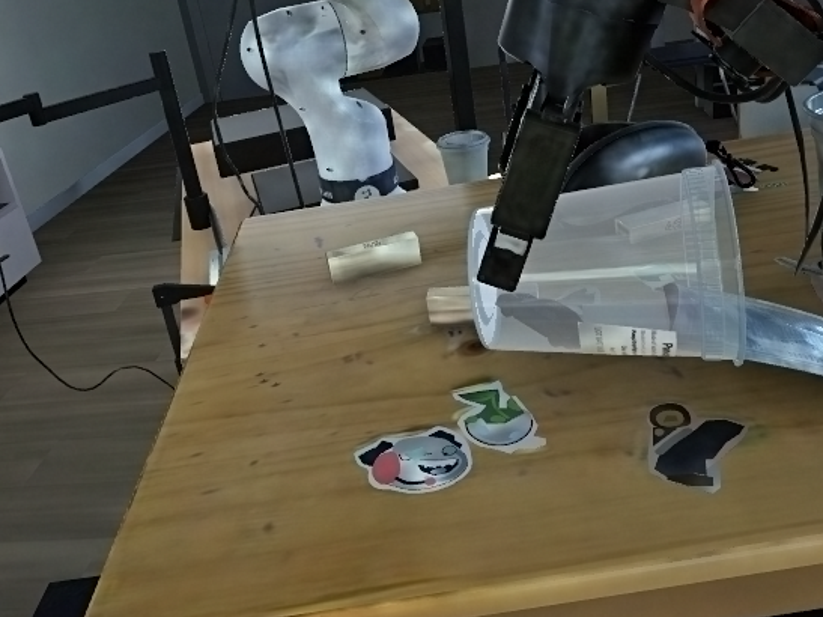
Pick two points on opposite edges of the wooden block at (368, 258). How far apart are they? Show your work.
Physical size ≈ 7.5 cm
Edges: (328, 269), (417, 246)
Apparent size = sqrt((417 - 328)^2 + (269 - 246)^2) = 92 px
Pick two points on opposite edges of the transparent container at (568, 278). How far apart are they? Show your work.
Physical size ≈ 13.8 cm
Edges: (469, 288), (741, 261)
Apparent size = sqrt((741 - 469)^2 + (288 - 261)^2) = 273 px
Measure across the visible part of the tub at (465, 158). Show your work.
Physical size ≈ 7.6 cm
Edges: (442, 160), (487, 153)
Apparent size = sqrt((487 - 442)^2 + (160 - 153)^2) = 46 px
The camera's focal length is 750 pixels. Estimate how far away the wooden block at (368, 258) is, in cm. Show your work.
Distance from the camera = focal length * physical size / apparent size = 750 * 7.5 / 92 = 61.1 cm
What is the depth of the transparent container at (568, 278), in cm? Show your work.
Distance from the camera = focal length * physical size / apparent size = 750 * 13.8 / 273 = 37.9 cm
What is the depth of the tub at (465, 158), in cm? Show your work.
Distance from the camera = focal length * physical size / apparent size = 750 * 7.6 / 46 = 123.9 cm
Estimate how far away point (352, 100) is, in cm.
108.0
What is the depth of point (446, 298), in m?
0.515
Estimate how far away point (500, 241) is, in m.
0.380
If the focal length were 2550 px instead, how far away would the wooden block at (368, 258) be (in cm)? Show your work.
Distance from the camera = focal length * physical size / apparent size = 2550 * 7.5 / 92 = 207.9 cm
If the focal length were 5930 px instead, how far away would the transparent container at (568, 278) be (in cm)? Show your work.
Distance from the camera = focal length * physical size / apparent size = 5930 * 13.8 / 273 = 299.8 cm
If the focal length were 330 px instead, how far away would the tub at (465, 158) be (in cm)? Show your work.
Distance from the camera = focal length * physical size / apparent size = 330 * 7.6 / 46 = 54.5 cm
